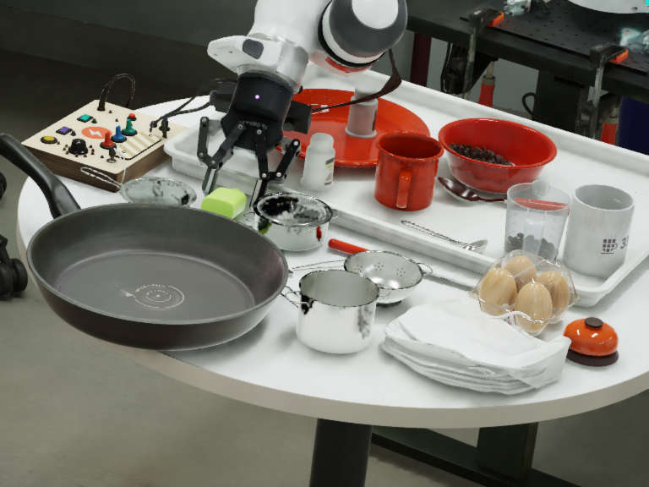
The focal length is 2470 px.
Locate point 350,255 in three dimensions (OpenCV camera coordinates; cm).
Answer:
(3.2, 1.5, 305.1)

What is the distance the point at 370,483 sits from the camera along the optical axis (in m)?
4.043

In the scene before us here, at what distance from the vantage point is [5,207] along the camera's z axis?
4.813m

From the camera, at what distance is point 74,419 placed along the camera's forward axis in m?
4.123

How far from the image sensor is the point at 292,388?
2.822 meters

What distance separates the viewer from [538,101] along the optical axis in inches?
147.42

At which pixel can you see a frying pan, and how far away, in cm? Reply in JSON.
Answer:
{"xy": [119, 279], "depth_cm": 300.6}

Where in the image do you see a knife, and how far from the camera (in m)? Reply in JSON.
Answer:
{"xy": [333, 242], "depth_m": 3.143}

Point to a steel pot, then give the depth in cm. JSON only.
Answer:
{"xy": [336, 296], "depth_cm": 297.3}

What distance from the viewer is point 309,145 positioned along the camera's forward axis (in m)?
3.421

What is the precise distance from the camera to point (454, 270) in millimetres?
3139

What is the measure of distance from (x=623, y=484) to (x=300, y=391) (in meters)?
1.428

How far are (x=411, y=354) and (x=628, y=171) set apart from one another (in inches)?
27.53

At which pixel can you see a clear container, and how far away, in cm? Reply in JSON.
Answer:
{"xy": [542, 226], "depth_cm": 309.9}

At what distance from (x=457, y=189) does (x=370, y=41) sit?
0.867ft

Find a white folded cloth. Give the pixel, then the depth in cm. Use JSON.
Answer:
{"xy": [468, 357], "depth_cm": 285.0}

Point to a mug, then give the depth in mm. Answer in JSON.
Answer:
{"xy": [587, 227], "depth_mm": 3125}

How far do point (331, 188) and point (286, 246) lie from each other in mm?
201

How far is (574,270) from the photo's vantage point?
315.7cm

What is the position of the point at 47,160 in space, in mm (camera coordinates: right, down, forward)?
(-365, -110, 3263)

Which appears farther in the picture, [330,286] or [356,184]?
[356,184]

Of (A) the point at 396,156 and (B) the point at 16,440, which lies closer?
(A) the point at 396,156

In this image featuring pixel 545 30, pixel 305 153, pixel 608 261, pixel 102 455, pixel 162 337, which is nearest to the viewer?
pixel 162 337
